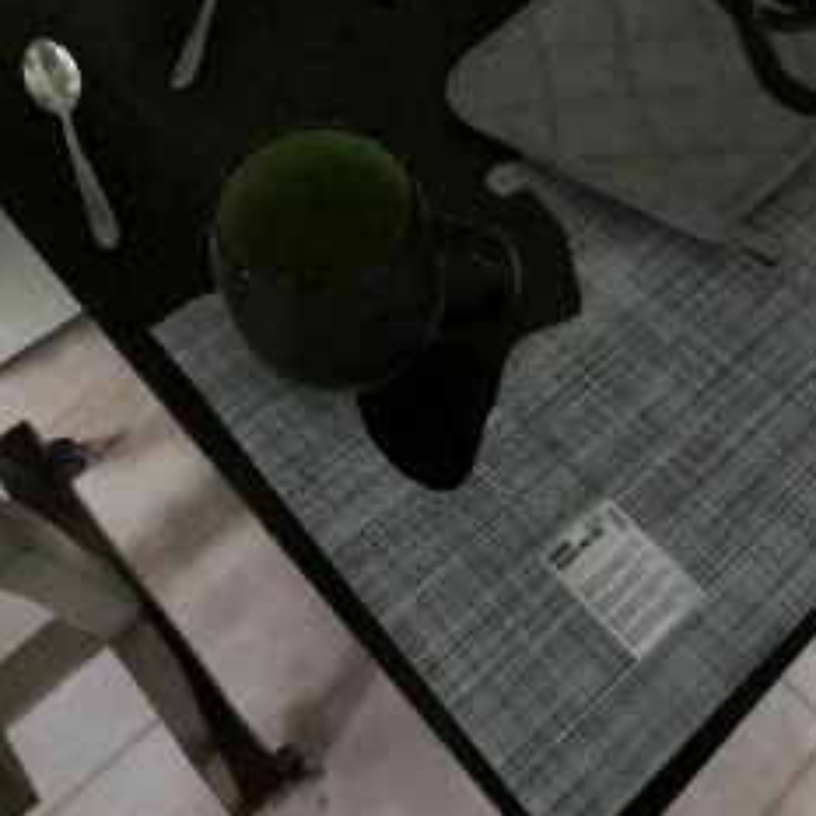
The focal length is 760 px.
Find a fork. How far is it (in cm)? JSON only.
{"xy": [197, 36], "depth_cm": 50.9}
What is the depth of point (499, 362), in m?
0.401
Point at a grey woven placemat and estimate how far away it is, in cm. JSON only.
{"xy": [558, 635], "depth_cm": 33.7}
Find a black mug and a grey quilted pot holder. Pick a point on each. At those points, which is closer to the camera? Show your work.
Black mug: at (365, 246), depth ≈ 40.8 cm
Grey quilted pot holder: at (649, 85), depth ≈ 46.6 cm
Compare the depths: 40.8 < 46.6
Closer to the camera: black mug
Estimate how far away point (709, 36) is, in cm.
48.6
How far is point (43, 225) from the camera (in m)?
0.453
